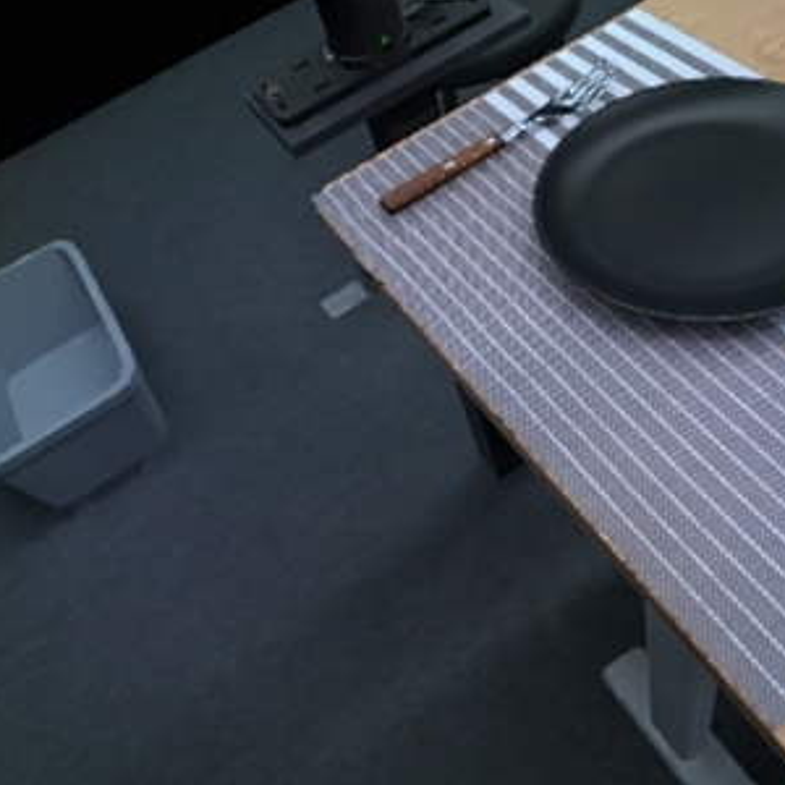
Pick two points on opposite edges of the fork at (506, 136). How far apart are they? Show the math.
True span ≈ 19.6 cm
Edges: (385, 211), (611, 72)
Apparent span = √((611 - 385)² + (211 - 72)²) = 265 px
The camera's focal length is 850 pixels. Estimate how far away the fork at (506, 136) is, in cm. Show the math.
Depth = focal length · true span / apparent span = 850 · 19.6 / 265 = 62.9 cm
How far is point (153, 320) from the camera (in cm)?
152.7
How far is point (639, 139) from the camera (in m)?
0.57
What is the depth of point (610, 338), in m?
0.49
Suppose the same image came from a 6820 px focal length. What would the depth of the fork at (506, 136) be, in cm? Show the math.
Depth = focal length · true span / apparent span = 6820 · 19.6 / 265 = 504.4 cm
